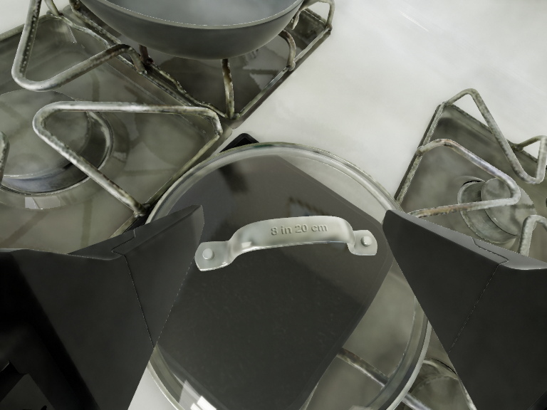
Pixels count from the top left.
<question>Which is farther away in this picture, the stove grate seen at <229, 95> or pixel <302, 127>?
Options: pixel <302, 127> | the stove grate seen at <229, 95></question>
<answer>pixel <302, 127></answer>
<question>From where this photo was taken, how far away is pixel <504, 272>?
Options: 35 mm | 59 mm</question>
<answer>59 mm</answer>
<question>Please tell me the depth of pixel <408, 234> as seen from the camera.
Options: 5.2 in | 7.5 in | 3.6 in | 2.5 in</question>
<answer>3.6 in</answer>
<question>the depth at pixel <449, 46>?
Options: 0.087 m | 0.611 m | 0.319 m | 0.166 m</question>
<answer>0.319 m</answer>
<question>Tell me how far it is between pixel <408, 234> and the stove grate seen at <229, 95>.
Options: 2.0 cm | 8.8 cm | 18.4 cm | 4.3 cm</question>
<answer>18.4 cm</answer>
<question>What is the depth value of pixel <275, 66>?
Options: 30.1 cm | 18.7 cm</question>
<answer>30.1 cm</answer>
